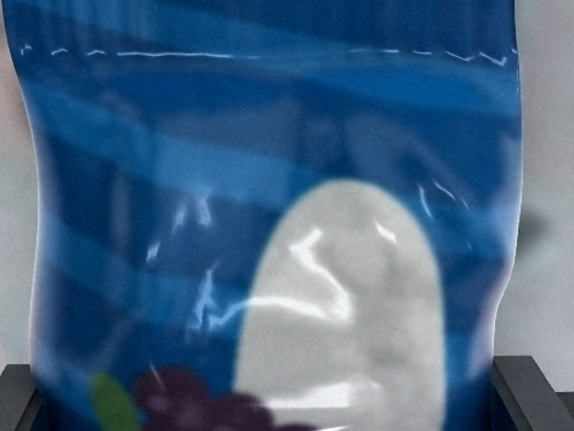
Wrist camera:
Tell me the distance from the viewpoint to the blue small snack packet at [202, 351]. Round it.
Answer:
13 centimeters
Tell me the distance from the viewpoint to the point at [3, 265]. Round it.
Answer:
20 centimeters
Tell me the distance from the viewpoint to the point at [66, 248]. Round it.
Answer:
13 centimeters
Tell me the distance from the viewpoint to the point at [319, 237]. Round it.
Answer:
13 centimeters
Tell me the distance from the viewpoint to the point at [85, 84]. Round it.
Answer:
14 centimeters
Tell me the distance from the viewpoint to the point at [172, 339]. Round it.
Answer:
13 centimeters
